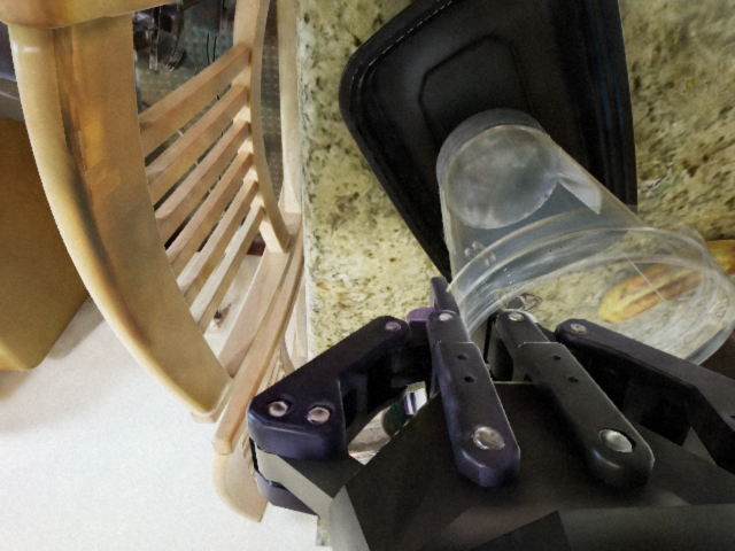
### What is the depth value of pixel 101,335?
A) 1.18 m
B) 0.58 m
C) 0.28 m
A

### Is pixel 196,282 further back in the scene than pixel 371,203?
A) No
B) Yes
B

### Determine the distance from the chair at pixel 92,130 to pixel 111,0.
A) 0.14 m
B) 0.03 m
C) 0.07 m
C

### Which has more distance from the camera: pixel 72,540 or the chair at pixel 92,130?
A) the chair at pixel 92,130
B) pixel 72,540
B

